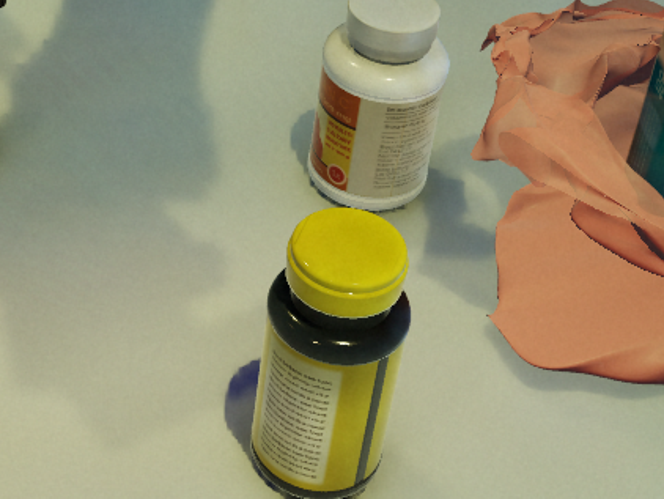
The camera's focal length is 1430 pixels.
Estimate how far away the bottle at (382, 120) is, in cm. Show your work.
Real size ~ 5.4 cm
Edge pixels: (316, 110), (435, 128)
Size in the image = sqrt((435 - 316)**2 + (128 - 110)**2) = 120 px
Depth = focal length * real size / size in the image = 1430 * 5.4 / 120 = 64.4 cm
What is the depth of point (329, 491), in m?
0.520
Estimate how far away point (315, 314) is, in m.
0.479
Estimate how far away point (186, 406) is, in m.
0.559
